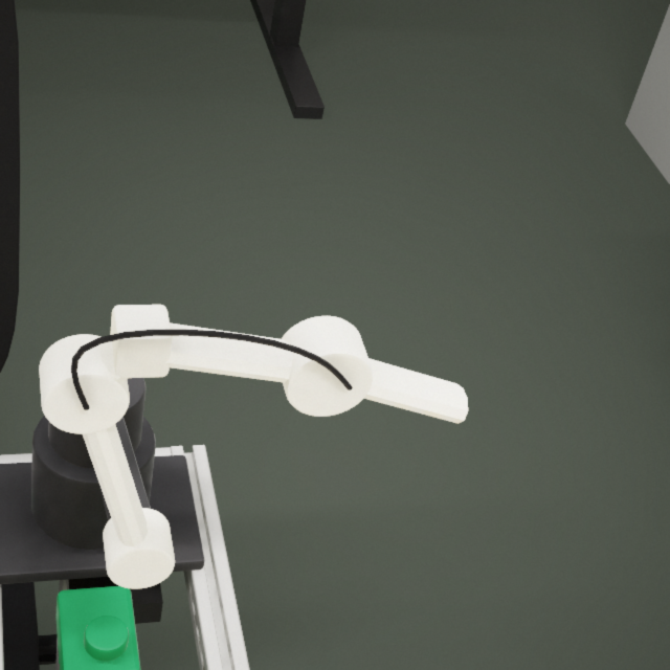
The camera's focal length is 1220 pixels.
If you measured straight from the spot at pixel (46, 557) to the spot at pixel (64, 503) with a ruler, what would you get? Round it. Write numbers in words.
Five centimetres
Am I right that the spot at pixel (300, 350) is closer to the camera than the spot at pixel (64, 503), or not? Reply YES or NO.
YES
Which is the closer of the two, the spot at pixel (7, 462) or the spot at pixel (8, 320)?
The spot at pixel (7, 462)
